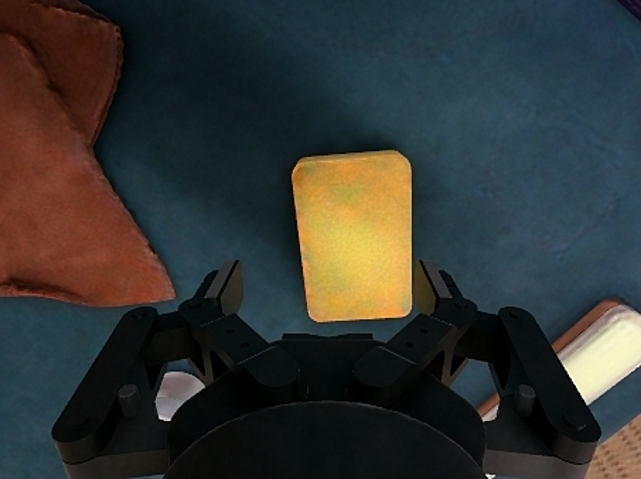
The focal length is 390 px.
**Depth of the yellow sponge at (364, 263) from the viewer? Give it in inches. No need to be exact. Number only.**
10

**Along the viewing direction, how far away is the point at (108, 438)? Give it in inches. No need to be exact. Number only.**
4

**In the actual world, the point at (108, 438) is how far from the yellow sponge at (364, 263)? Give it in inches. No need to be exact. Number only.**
7

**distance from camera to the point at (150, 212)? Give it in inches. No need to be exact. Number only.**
11

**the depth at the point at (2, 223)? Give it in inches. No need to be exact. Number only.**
10

